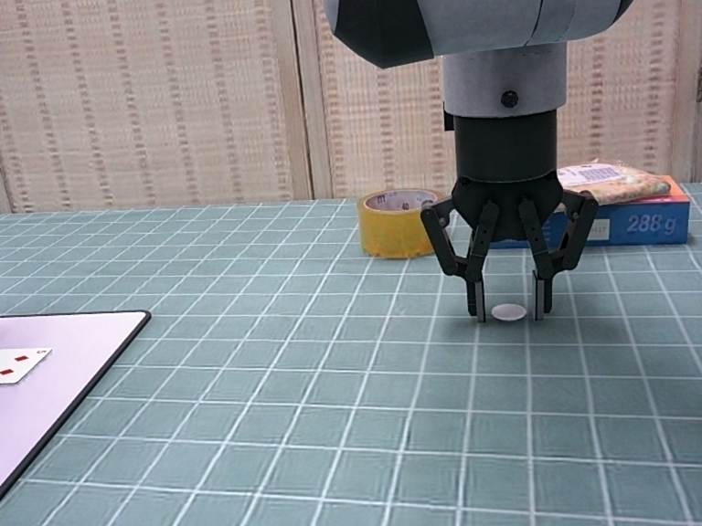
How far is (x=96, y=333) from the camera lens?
63.3cm

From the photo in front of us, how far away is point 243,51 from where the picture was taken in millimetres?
946

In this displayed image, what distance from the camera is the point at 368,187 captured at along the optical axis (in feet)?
3.240

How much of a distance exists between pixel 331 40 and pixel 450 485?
66.7cm

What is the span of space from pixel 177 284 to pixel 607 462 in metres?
0.470

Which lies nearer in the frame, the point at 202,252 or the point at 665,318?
the point at 665,318

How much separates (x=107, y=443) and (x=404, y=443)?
19.9cm

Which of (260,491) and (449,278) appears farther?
(449,278)

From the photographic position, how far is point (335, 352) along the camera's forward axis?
1.858 feet

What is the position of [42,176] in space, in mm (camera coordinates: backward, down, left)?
(-1064, -129, 461)

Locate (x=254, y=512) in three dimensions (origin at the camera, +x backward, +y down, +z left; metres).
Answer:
(-0.400, 0.140, 0.054)

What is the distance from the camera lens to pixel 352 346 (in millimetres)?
572

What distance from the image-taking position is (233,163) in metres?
1.008

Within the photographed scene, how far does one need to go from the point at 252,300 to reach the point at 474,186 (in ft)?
0.821

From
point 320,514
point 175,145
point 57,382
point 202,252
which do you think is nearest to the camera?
point 320,514

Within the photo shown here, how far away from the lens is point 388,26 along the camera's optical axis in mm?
375

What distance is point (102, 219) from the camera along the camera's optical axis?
3.249 ft
